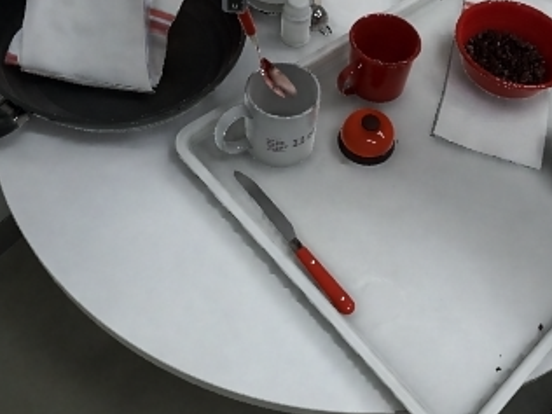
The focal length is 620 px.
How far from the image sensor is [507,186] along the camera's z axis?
2.402ft

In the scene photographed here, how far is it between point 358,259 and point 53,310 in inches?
36.56

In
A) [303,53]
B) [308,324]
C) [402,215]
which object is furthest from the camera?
[303,53]

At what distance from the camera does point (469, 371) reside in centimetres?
62.4

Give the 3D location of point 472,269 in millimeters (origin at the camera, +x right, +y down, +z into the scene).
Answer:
(218, 69, 677)

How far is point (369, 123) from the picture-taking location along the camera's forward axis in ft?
2.35

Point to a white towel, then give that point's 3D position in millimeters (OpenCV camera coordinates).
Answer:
[126, 18], at (-175, -225, 746)

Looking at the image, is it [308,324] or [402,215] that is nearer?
[308,324]

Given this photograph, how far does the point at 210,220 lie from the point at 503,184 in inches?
13.84

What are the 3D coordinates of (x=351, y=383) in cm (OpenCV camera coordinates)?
(7.6, 16.9, 62.3)

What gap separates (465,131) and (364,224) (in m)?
0.19

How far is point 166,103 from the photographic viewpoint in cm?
77.7

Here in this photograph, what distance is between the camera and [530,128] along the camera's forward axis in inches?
30.39

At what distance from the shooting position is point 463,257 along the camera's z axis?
0.68m

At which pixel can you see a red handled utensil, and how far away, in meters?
[248,27], 0.581 meters

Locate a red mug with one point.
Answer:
(378, 77)

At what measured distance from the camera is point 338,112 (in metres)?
0.78

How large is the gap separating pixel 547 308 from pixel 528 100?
0.959ft

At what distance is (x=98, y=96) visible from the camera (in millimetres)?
778
